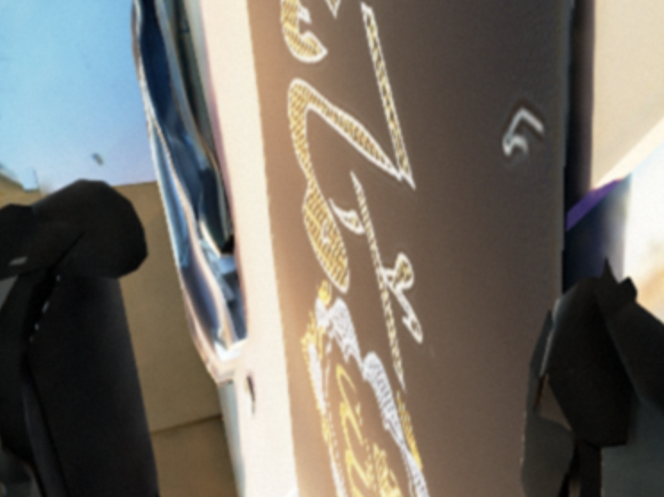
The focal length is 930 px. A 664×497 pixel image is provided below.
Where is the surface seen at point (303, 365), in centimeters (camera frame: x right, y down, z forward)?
(-1.3, 5.3, 42.3)

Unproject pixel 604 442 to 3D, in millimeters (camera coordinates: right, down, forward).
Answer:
(30, 21, 100)

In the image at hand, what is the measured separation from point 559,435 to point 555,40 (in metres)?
0.07

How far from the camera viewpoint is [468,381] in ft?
0.70

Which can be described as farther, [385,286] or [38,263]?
[385,286]

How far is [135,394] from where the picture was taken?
123mm

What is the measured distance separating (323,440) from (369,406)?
0.10 meters

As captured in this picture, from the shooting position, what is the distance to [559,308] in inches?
4.78

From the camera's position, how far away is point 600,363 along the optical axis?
11.0cm

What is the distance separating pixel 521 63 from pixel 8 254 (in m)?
0.10

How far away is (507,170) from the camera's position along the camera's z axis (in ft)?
0.57

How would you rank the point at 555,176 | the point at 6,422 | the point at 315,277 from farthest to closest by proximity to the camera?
the point at 315,277
the point at 555,176
the point at 6,422

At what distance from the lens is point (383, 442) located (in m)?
0.30

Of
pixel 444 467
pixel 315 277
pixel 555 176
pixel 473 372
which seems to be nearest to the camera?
pixel 555 176

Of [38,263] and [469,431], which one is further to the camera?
[469,431]

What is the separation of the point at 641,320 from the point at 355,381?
0.719ft

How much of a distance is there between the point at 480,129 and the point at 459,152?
0.045 ft

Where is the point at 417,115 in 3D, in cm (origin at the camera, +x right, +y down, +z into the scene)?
(2.0, -3.1, 21.6)

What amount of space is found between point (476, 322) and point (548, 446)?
94 mm

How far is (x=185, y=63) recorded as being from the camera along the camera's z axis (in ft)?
2.13

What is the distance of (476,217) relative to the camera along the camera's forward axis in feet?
0.63

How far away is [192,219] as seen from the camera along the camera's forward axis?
63.6cm

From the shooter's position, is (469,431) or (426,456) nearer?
(469,431)
